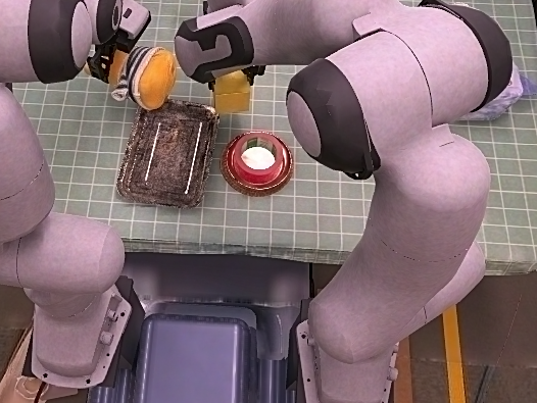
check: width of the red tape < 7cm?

No.

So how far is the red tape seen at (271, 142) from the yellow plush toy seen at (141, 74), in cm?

30cm.

